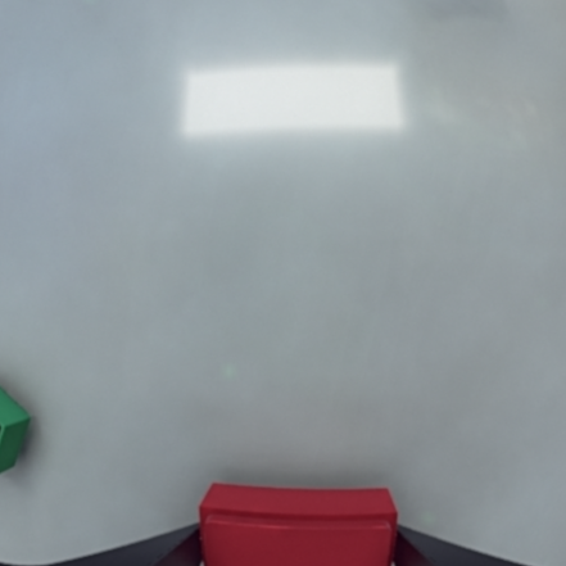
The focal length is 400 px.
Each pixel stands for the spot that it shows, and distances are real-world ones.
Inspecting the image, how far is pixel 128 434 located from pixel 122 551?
0.070 meters

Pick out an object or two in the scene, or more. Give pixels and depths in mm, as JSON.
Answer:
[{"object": "red toy brick", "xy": [241, 531], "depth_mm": 109}]

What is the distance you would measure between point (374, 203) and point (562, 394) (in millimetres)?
117

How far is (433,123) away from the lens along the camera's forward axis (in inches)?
5.89

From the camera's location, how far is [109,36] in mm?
162

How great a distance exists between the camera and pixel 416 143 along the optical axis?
0.150 metres

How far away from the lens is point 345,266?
0.148 m

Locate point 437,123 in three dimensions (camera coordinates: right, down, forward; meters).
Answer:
(0.064, -0.066, 0.150)

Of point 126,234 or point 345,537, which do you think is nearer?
point 345,537

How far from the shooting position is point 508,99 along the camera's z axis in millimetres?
148

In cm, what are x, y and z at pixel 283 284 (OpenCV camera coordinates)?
(0.0, 0.0, 14.9)

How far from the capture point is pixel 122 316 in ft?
0.499

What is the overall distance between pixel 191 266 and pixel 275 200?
0.041 metres

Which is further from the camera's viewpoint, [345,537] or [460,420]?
[460,420]

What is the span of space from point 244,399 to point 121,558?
78mm

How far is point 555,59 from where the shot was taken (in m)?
0.148

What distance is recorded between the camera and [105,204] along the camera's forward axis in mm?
155
